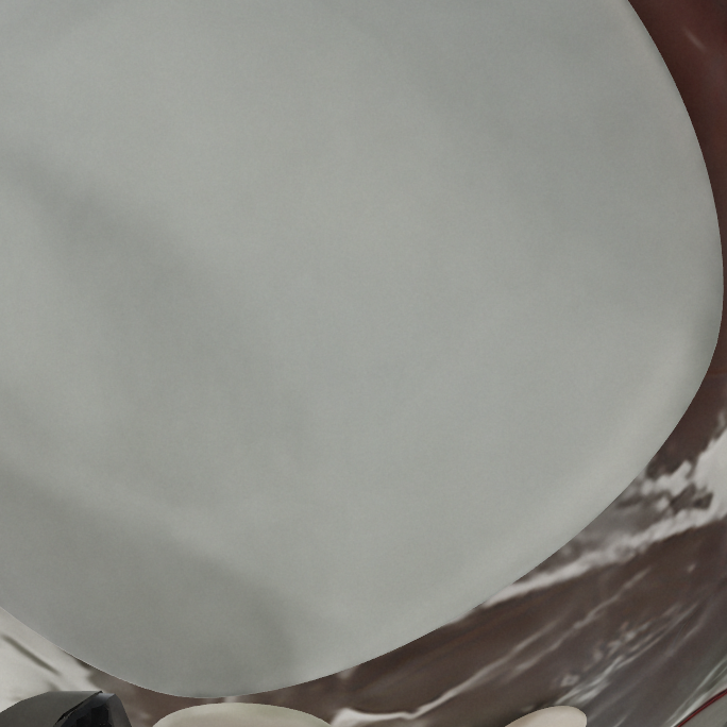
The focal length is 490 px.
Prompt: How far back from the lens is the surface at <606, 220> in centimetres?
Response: 8 cm from the camera.

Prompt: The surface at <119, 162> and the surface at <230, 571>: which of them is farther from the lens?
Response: My answer is the surface at <230, 571>.

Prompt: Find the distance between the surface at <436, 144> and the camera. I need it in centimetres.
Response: Its depth is about 8 cm.

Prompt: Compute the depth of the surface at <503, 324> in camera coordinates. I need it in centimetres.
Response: I'd say 9 cm.

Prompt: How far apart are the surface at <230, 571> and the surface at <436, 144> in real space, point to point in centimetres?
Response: My estimate is 10 cm.

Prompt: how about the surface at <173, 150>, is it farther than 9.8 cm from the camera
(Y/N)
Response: N

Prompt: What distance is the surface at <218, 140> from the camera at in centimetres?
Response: The camera is 8 cm from the surface at <218, 140>.

